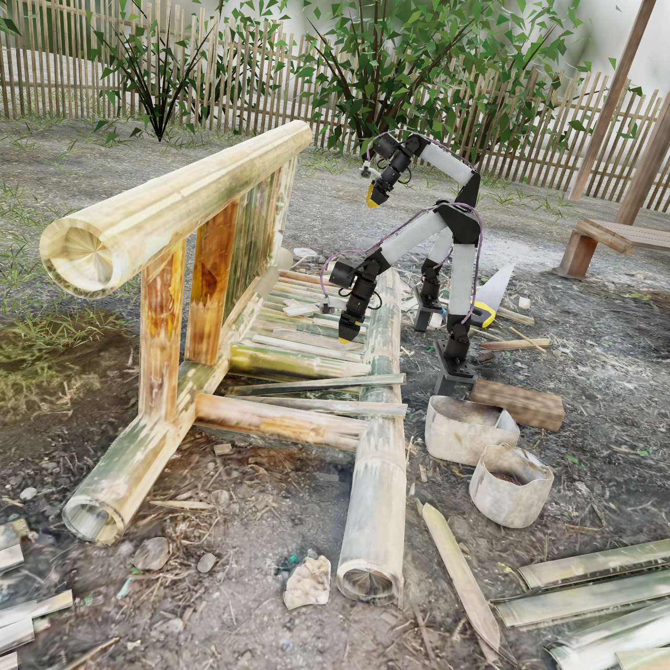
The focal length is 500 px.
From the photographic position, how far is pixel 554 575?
38.47 inches

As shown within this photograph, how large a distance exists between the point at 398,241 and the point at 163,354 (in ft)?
2.165

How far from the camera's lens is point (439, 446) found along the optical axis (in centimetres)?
123.6

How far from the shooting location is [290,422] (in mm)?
1150

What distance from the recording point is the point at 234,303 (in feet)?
5.023

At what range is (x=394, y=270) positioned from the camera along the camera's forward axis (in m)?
2.128

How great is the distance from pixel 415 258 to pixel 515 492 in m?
1.723

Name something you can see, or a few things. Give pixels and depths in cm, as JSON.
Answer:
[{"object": "off-white container", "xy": [464, 436], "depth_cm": 121.8}, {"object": "long pale strip", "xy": [312, 349], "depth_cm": 146.0}, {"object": "yellow handled hand saw", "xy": [493, 294], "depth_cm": 215.2}, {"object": "loose slat", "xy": [366, 382], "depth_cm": 130.7}]

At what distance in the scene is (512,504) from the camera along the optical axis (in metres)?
1.051

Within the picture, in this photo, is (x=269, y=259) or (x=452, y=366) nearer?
(x=452, y=366)

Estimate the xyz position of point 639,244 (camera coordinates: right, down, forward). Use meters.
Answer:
(1.417, -0.420, 2.328)

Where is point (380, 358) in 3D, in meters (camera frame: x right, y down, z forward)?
(0.129, 0.066, 1.430)

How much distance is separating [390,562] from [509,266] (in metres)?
1.853

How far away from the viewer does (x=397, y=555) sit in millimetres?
871

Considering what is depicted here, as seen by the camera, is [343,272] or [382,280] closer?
[343,272]

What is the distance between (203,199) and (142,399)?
1.394ft

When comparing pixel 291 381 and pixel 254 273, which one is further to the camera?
pixel 254 273

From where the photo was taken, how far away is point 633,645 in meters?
0.845
